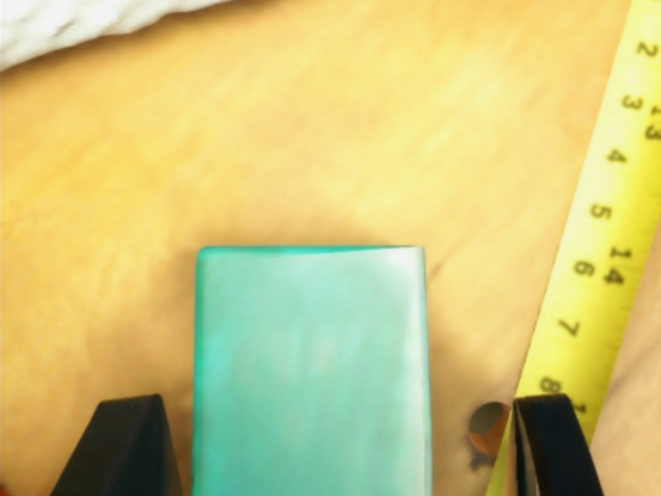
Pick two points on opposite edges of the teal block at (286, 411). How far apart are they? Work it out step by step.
Real span ≈ 2.7 cm
Edges: (192, 411), (431, 411)
Span in pixels = 431 − 192 = 239 px
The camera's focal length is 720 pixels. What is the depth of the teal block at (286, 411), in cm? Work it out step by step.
Distance from the camera = focal length × real span ÷ span in pixels = 720 × 2.7 ÷ 239 = 8.1 cm
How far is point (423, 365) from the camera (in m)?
0.083
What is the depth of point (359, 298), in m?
0.083
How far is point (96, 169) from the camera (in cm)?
12.2
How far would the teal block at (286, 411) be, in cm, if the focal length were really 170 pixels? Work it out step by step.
Distance from the camera = focal length × real span ÷ span in pixels = 170 × 2.7 ÷ 239 = 1.9 cm
